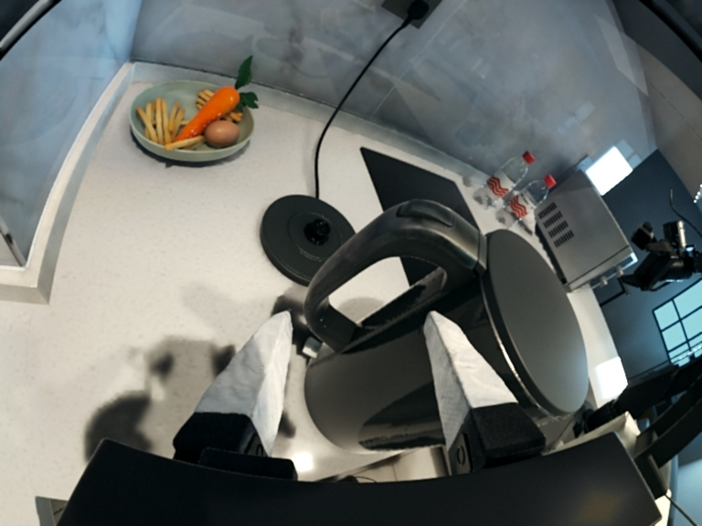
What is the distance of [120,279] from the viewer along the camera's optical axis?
24.0 cm

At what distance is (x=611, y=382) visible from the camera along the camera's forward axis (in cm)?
81.7

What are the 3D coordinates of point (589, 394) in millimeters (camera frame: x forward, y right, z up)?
(688, 747, -414)

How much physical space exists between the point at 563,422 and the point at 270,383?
1.129 metres

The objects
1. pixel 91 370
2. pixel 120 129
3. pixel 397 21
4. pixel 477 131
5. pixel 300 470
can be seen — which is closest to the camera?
pixel 91 370

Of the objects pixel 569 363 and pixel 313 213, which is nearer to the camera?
pixel 569 363

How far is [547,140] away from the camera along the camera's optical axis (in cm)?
76.2

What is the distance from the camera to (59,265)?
205mm

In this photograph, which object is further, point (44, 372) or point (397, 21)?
point (397, 21)

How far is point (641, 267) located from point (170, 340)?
2.552 feet

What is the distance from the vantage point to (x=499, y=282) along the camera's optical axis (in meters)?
0.143

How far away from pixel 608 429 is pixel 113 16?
2.833 ft

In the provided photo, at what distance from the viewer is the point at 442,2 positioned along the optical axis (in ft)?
1.262

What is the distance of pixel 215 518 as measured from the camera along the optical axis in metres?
0.031

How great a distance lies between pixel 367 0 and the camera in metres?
0.373

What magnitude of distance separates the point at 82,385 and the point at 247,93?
1.486 ft

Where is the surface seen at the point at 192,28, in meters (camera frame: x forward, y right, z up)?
(0.341, -0.255, 0.377)
